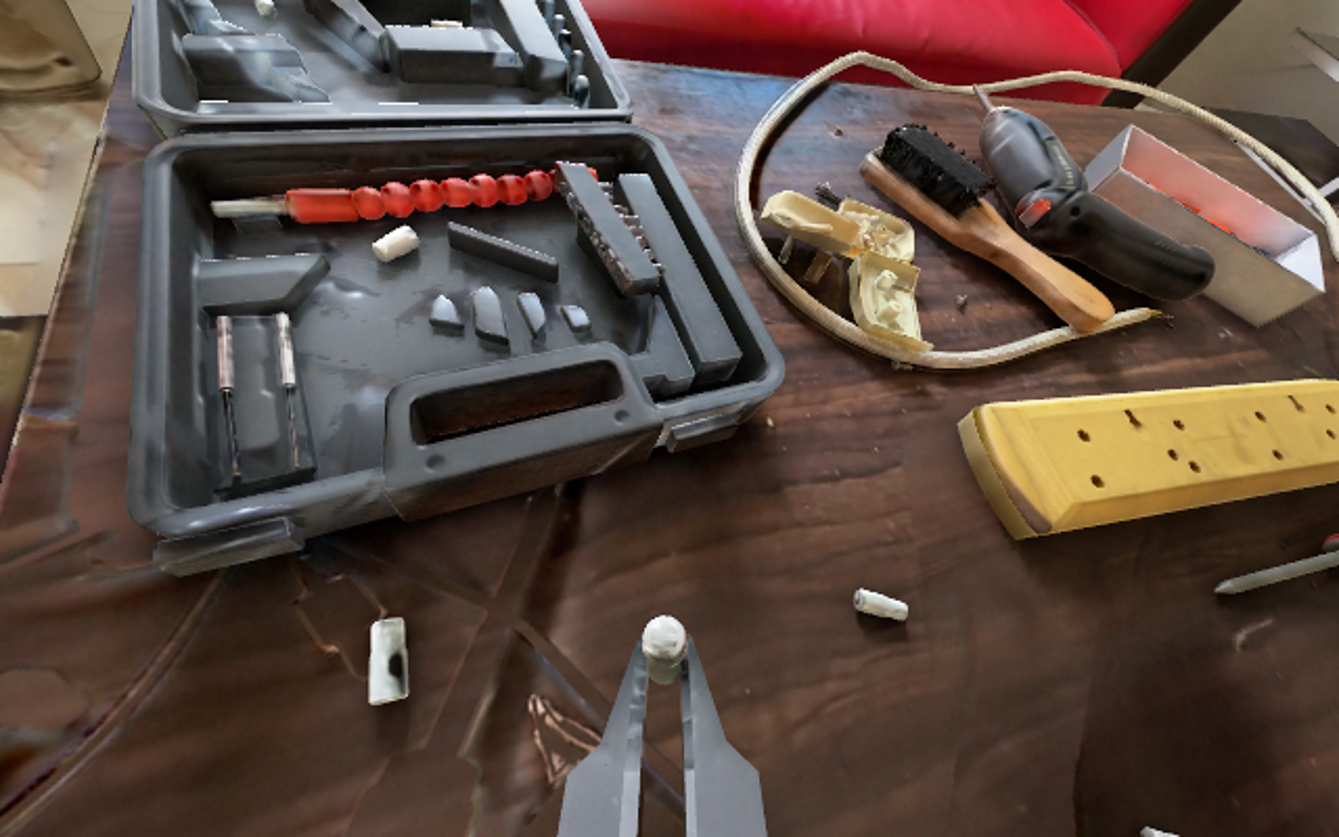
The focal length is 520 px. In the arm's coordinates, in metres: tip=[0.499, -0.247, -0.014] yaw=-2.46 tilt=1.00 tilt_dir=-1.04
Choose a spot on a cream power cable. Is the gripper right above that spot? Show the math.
Cream power cable: pixel (999, 352)
Going straight down, the gripper lands at: (625, 653)
Gap right in the picture ≈ 0.199 m
Gap up in the picture ≈ 0.153 m
Picture right, in the arm's axes = (cos(yaw), sin(yaw)) = (cos(-2.46), sin(-2.46)) = (-0.777, -0.630)
Picture up, in the arm's axes = (-sin(yaw), cos(yaw)) = (0.630, -0.777)
Move = gap right · picture right + gap up · picture up = 0.199 · (-0.777, -0.630) + 0.153 · (0.630, -0.777) = (-0.058, -0.244) m
Target = tip + move = (0.499, -0.247) + (-0.058, -0.244) = (0.441, -0.491) m
Distance to move = √((-0.058)² + (-0.244)²) = 0.251 m
Lined up (within 0.02 m)? 0.251 ≥ 0.02, so no
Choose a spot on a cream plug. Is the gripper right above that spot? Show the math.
Cream plug: pixel (823, 220)
Going straight down, the gripper lands at: (625, 653)
Gap right in the picture ≈ 0.087 m
Gap up in the picture ≈ 0.198 m
Picture right, in the arm's axes = (cos(yaw), sin(yaw)) = (cos(-2.46), sin(-2.46)) = (-0.777, -0.630)
Picture up, in the arm's axes = (-sin(yaw), cos(yaw)) = (0.630, -0.777)
Move = gap right · picture right + gap up · picture up = 0.087 · (-0.777, -0.630) + 0.198 · (0.630, -0.777) = (0.057, -0.209) m
Target = tip + move = (0.499, -0.247) + (0.057, -0.209) = (0.556, -0.456) m
Distance to move = √(0.057² + (-0.209)²) = 0.217 m
Lined up (within 0.02 m)? 0.217 ≥ 0.02, so no
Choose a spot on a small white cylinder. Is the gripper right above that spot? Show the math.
Small white cylinder: pixel (386, 658)
Going straight down, the gripper lands at: (625, 653)
Gap right in the picture ≈ -0.072 m
Gap up in the picture ≈ -0.003 m
Picture right, in the arm's axes = (cos(yaw), sin(yaw)) = (cos(-2.46), sin(-2.46)) = (-0.777, -0.630)
Picture up, in the arm's axes = (-sin(yaw), cos(yaw)) = (0.630, -0.777)
Move = gap right · picture right + gap up · picture up = -0.072 · (-0.777, -0.630) + (-0.003) · (0.630, -0.777) = (0.054, 0.048) m
Target = tip + move = (0.499, -0.247) + (0.054, 0.048) = (0.553, -0.199) m
Distance to move = √(0.054² + 0.048²) = 0.072 m
Lined up (within 0.02 m)? 0.072 ≥ 0.02, so no
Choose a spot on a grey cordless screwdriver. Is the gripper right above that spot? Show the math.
Grey cordless screwdriver: pixel (1026, 141)
Going straight down, the gripper lands at: (625, 653)
Gap right in the picture ≈ 0.257 m
Gap up in the picture ≈ 0.320 m
Picture right, in the arm's axes = (cos(yaw), sin(yaw)) = (cos(-2.46), sin(-2.46)) = (-0.777, -0.630)
Picture up, in the arm's axes = (-sin(yaw), cos(yaw)) = (0.630, -0.777)
Move = gap right · picture right + gap up · picture up = 0.257 · (-0.777, -0.630) + 0.320 · (0.630, -0.777) = (0.002, -0.411) m
Target = tip + move = (0.499, -0.247) + (0.002, -0.411) = (0.501, -0.658) m
Distance to move = √(0.002² + (-0.411)²) = 0.411 m
Lined up (within 0.02 m)? 0.411 ≥ 0.02, so no
